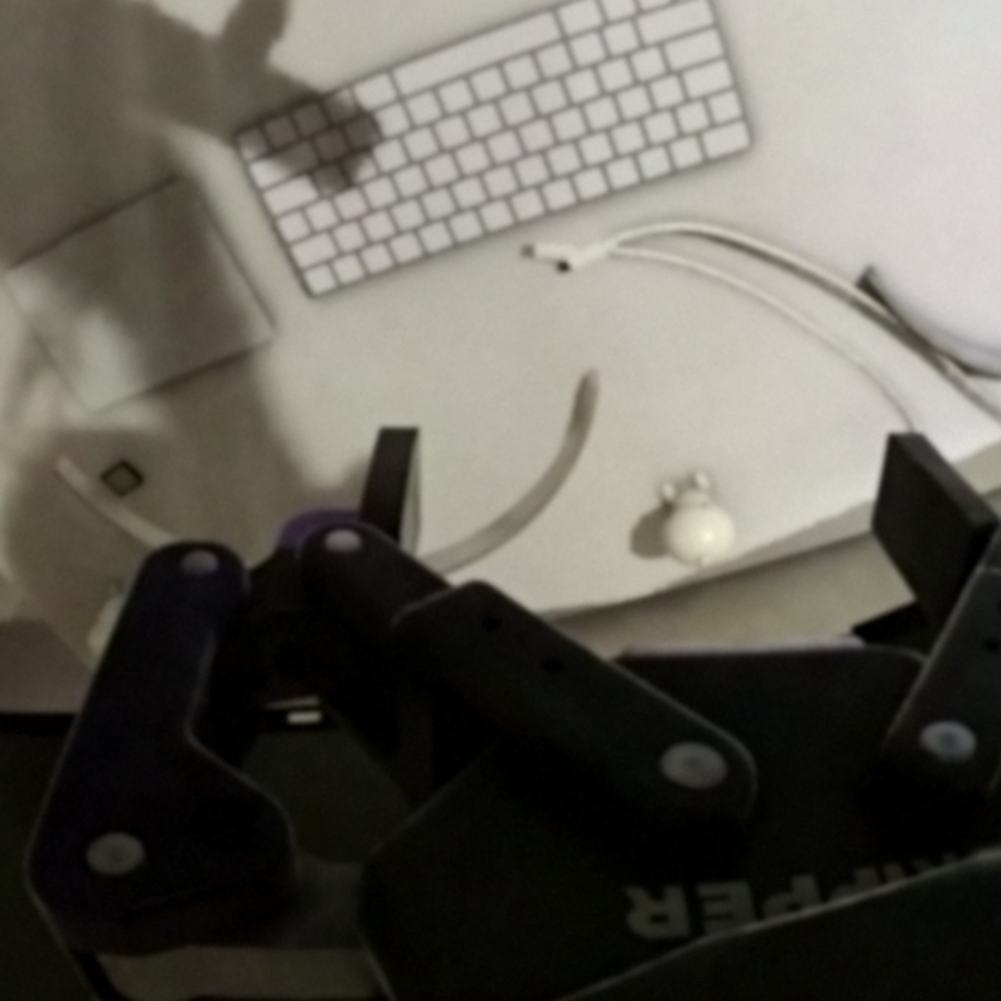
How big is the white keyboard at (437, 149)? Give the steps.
Physical size ≈ 27.9 cm
Endpoints: (265, 208), (728, 50)
Size in the image = √((728 − 265)² + (208 − 50)²) = 489 px
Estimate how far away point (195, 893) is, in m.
0.062
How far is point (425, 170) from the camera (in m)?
0.497
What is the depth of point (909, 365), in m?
0.579
